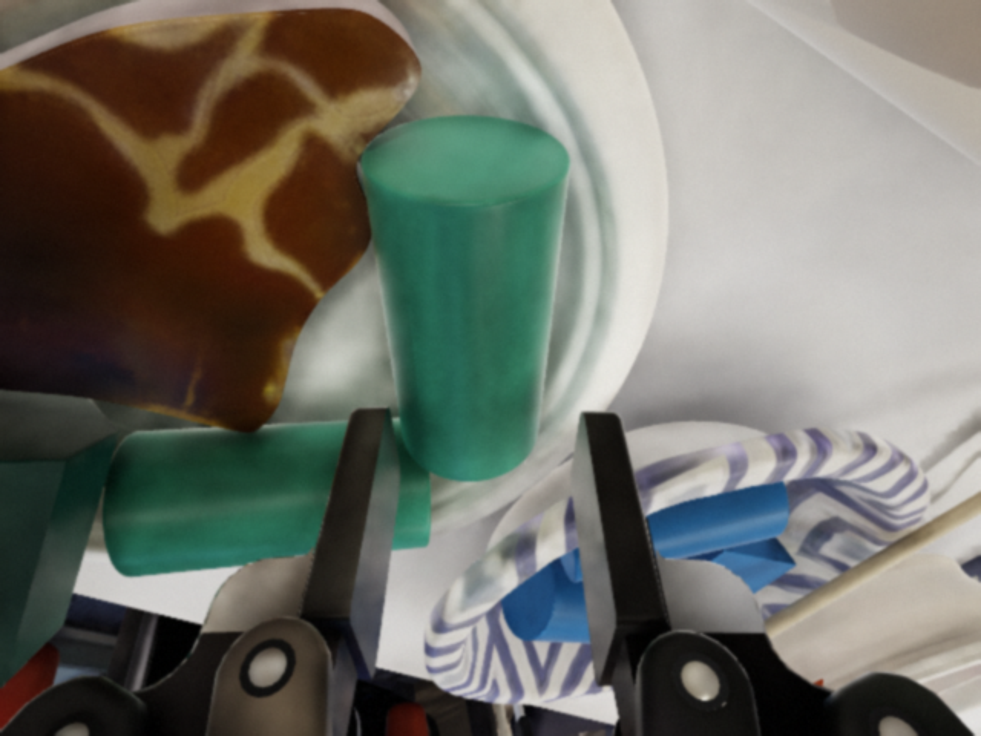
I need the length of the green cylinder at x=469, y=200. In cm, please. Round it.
6 cm

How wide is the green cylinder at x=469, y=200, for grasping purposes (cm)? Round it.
3 cm

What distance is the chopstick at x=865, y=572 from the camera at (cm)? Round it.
16 cm

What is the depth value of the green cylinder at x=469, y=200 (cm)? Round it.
7 cm

